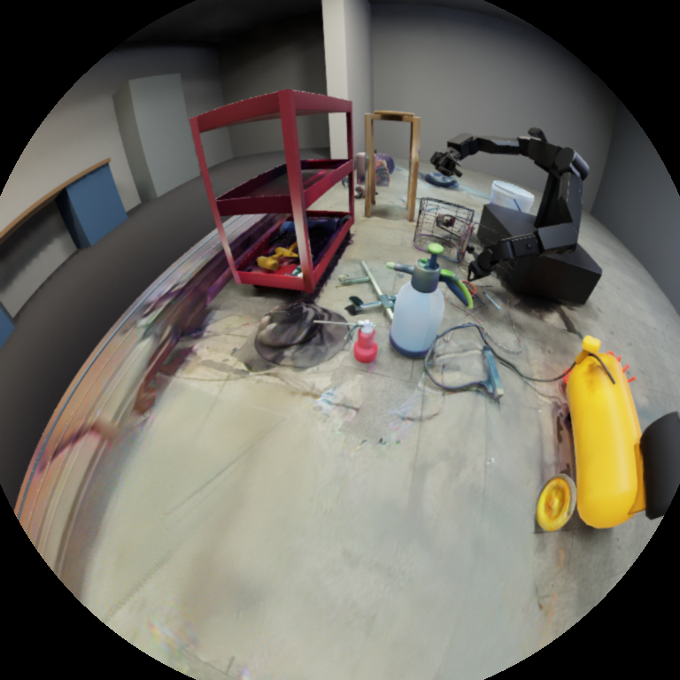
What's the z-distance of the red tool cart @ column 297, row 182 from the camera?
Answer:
roughly 591 millimetres
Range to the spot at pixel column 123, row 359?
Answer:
roughly 648 millimetres
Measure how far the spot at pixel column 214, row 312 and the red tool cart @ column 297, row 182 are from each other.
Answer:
roughly 635 millimetres
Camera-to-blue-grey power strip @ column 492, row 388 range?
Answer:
roughly 671 millimetres
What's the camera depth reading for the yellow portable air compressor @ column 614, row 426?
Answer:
roughly 318 millimetres
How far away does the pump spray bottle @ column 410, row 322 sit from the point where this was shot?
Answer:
roughly 670 millimetres
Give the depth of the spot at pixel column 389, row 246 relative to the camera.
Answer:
roughly 1242 millimetres
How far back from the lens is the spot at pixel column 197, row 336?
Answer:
roughly 884 millimetres
